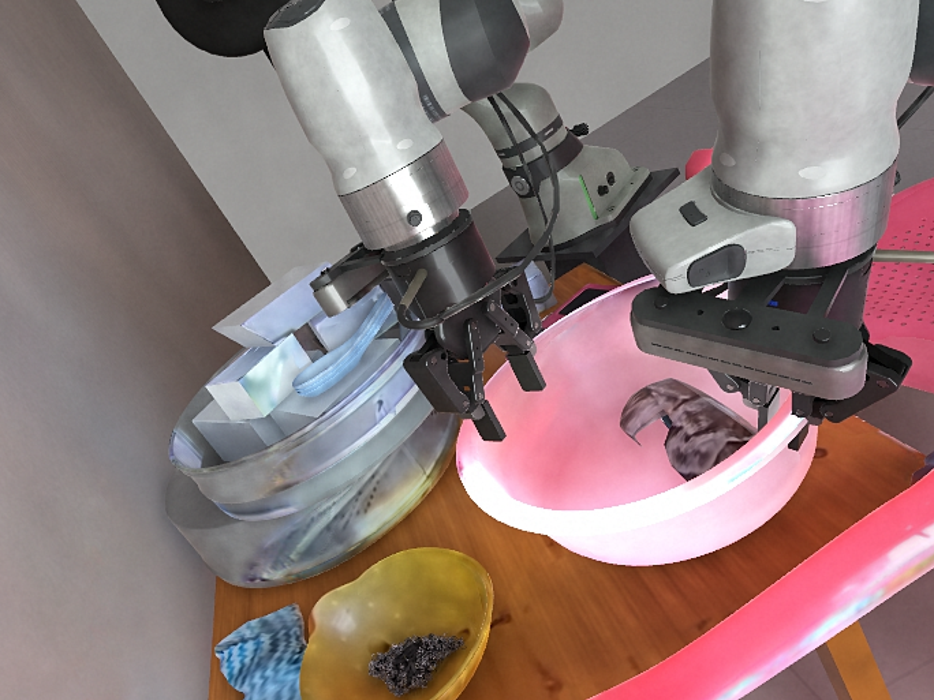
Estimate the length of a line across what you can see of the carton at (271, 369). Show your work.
Actual size ≈ 11.6 cm
Edges: (223, 410), (300, 346)
Size in the image = sqrt((300 - 223)^2 + (410 - 346)^2) = 100 px
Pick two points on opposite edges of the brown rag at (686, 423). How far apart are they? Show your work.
Actual size ≈ 6.6 cm
Edges: (666, 451), (708, 395)
Size in the image = sqrt((708 - 666)^2 + (451 - 395)^2) = 70 px
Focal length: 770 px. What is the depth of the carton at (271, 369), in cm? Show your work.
Distance from the camera = focal length * actual size / size in the image = 770 * 11.6 / 100 = 89.3 cm
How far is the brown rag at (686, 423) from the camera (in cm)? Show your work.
Distance from the camera = focal length * actual size / size in the image = 770 * 6.6 / 70 = 72.6 cm
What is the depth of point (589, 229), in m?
1.207
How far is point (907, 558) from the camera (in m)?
0.451
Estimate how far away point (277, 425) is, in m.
0.874
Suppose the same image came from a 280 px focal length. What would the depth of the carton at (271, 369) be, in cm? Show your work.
Distance from the camera = focal length * actual size / size in the image = 280 * 11.6 / 100 = 32.5 cm
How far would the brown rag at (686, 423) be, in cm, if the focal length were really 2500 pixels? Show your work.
Distance from the camera = focal length * actual size / size in the image = 2500 * 6.6 / 70 = 235.7 cm
